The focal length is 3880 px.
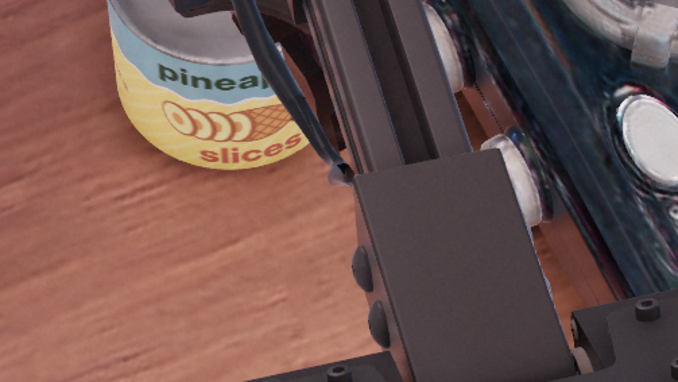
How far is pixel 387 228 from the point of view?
2.292 ft

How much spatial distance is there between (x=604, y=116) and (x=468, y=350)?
368 millimetres

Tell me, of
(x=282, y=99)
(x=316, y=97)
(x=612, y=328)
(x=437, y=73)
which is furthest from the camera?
(x=316, y=97)

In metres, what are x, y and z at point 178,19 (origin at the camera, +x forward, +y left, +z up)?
(1.047, 0.043, 0.046)

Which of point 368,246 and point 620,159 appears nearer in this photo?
point 368,246

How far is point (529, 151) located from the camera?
40.95 inches

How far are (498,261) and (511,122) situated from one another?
360mm

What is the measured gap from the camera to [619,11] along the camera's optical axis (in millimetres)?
1050

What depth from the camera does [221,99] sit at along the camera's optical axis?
104.7 centimetres

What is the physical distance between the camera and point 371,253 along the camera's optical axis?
2.301ft

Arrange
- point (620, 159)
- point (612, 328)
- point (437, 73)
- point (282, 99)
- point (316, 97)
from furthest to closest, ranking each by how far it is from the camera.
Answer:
point (620, 159), point (316, 97), point (282, 99), point (437, 73), point (612, 328)

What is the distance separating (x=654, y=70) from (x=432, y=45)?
0.315 metres

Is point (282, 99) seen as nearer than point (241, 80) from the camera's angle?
Yes

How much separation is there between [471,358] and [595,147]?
1.176 ft

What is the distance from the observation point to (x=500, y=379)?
673 millimetres

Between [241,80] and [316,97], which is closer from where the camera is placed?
[316,97]

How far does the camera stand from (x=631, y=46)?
3.437ft

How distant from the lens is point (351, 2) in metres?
0.746

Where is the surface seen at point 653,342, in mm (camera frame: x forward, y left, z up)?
(667, -54, -26)

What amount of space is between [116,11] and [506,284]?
369 mm

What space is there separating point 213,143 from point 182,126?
0.034 feet

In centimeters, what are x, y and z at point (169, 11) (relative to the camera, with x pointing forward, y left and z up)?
(104.8, 4.6, 4.8)

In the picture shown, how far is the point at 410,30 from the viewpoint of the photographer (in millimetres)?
740
